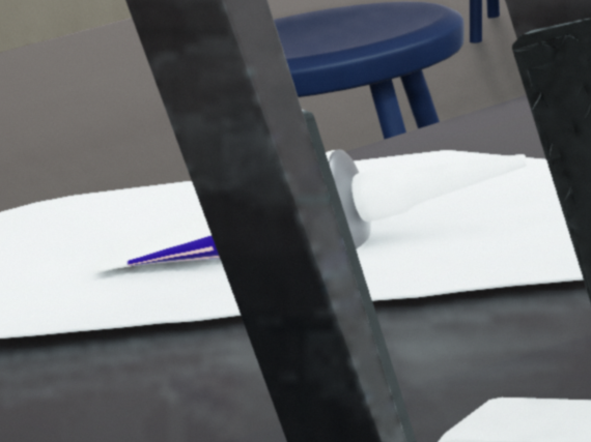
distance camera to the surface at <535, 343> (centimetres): 53
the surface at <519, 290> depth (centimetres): 57
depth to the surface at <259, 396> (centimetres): 53
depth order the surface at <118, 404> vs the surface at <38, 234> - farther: surface at <38, 234>
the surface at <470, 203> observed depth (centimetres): 64
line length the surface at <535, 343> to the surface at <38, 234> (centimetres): 20
